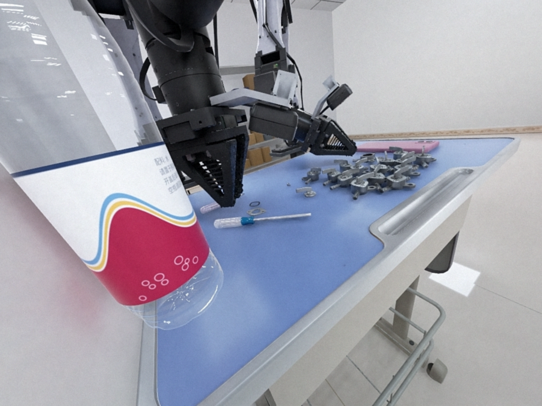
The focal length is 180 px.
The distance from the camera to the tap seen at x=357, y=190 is 24.1 cm.
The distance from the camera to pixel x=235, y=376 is 9.2 cm.
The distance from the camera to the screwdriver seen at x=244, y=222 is 22.8 cm.
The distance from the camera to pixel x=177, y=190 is 10.7 cm.
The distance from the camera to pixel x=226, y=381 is 9.1 cm.
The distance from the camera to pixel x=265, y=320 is 11.7 cm.
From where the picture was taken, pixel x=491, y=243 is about 102.2 cm away.
